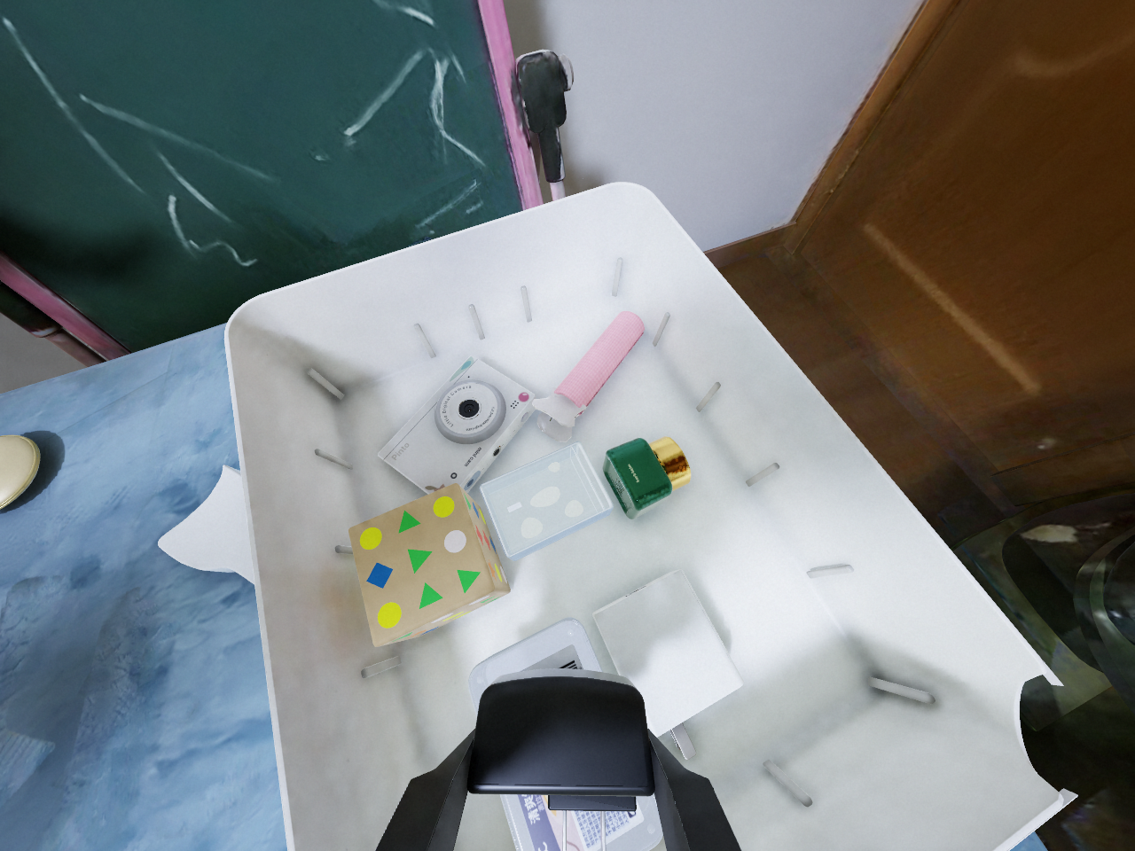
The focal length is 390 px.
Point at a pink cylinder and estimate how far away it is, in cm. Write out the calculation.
Location: (623, 335)
Edge pixels: (543, 431), (627, 311)
Size in the image = sqrt((627 - 543)**2 + (431 - 311)**2) = 146 px
Physical size ~ 10.5 cm
Distance from the camera = focal length * physical size / size in the image = 390 * 10.5 / 146 = 28.0 cm
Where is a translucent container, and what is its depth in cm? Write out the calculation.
Location: (518, 515)
Edge pixels: (494, 524), (597, 474)
Size in the image = sqrt((597 - 494)**2 + (524 - 474)**2) = 114 px
Physical size ~ 6.4 cm
Distance from the camera = focal length * physical size / size in the image = 390 * 6.4 / 114 = 21.9 cm
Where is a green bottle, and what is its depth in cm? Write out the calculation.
Location: (638, 486)
Edge pixels: (620, 445), (653, 508)
Size in the image = sqrt((653 - 620)**2 + (508 - 445)**2) = 71 px
Physical size ~ 4.1 cm
Distance from the camera = focal length * physical size / size in the image = 390 * 4.1 / 71 = 22.5 cm
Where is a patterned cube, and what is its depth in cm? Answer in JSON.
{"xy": [416, 583], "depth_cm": 17.7}
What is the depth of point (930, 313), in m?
0.981
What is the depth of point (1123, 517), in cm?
65.0
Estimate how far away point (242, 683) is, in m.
0.211
